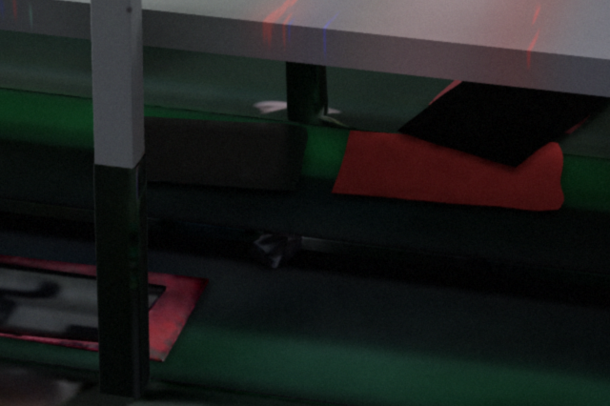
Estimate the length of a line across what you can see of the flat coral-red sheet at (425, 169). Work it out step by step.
True size ≈ 28.0 cm
Endpoints: (341, 164), (560, 177)
Size in the image = √((560 - 341)² + (177 - 164)²) = 219 px
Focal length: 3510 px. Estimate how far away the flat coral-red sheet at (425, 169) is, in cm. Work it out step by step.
Distance from the camera = focal length × true size / size in the image = 3510 × 28.0 / 219 = 448.8 cm
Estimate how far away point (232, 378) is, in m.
4.04
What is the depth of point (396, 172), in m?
4.46
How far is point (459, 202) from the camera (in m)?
4.38
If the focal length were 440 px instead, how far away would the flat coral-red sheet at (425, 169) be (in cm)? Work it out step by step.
Distance from the camera = focal length × true size / size in the image = 440 × 28.0 / 219 = 56.3 cm
